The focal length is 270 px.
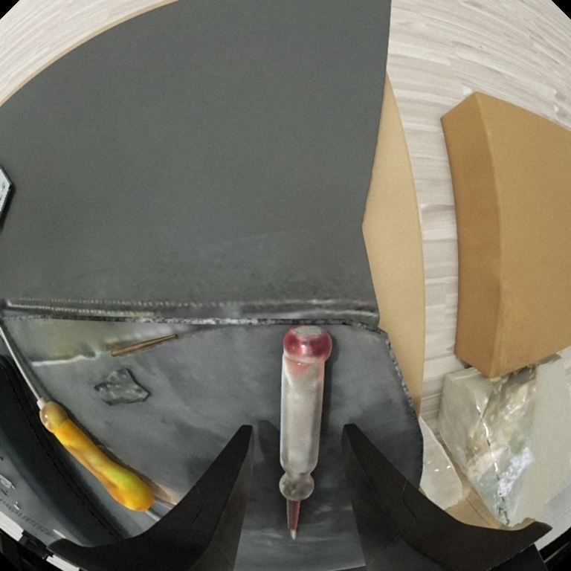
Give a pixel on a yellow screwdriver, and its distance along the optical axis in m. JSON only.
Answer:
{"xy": [131, 488], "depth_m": 0.097}

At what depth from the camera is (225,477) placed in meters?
0.062

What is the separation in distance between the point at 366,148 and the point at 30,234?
0.530 ft

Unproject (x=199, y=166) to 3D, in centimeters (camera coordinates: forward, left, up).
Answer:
(8.8, 3.1, 4.3)

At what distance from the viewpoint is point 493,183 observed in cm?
26.6

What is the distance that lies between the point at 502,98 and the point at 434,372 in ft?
1.929

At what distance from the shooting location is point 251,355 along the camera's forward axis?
96 millimetres

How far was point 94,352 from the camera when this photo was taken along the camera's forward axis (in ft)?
0.321

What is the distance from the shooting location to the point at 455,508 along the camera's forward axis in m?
0.289

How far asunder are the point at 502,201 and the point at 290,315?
0.351 meters

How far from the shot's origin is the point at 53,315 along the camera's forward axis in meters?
0.096

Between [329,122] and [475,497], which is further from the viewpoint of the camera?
[475,497]

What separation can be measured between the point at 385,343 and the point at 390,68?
49.0 cm

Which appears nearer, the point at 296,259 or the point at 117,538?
the point at 296,259

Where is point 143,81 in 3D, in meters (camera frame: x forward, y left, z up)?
(0.080, 0.061, 0.087)

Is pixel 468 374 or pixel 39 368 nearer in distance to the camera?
pixel 39 368

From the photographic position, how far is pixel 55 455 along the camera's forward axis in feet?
0.353

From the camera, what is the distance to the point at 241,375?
0.098m
